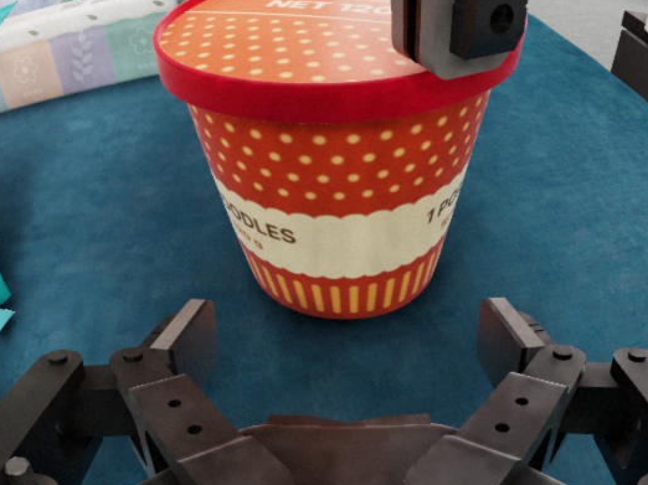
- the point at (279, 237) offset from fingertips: 22 mm left, 27 mm up, 7 mm forward.
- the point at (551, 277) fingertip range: 112 mm.
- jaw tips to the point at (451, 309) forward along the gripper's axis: 42 mm.
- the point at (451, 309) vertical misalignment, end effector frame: 15 mm down.
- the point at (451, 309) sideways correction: 45 mm right.
